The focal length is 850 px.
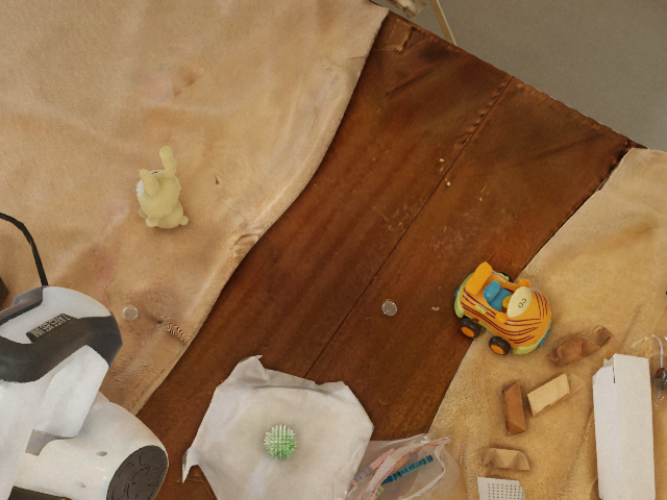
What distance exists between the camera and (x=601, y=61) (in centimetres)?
230.6

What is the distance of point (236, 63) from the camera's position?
1.26 m

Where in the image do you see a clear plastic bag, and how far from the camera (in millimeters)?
(367, 465), 995 millimeters

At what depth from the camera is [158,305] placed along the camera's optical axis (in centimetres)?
107.4

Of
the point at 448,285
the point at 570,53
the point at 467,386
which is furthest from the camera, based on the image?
the point at 570,53

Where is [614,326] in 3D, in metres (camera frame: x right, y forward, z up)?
(0.369, 1.116, -0.101)

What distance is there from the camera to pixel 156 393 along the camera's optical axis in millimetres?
1034

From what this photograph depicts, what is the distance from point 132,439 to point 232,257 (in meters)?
0.40

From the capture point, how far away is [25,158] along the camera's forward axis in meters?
1.16

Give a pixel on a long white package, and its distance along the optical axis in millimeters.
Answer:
[631, 425], 994 millimeters

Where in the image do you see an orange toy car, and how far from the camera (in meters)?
(511,305), 1.053 meters

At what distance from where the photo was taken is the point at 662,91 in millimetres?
2279

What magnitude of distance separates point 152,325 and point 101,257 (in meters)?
0.12

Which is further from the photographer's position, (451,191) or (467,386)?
(451,191)

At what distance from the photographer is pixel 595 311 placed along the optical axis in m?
1.12

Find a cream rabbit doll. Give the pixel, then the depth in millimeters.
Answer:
[153, 199], 1047 millimeters

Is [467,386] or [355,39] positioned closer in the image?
[467,386]

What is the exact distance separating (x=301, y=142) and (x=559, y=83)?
51.09 inches

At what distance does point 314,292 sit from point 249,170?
198 mm

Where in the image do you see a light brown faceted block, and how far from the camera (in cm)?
[520,457], 101.1 cm

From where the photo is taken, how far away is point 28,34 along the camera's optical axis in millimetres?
1257

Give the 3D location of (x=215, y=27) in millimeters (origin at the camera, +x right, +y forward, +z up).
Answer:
(-180, 1290, 339)
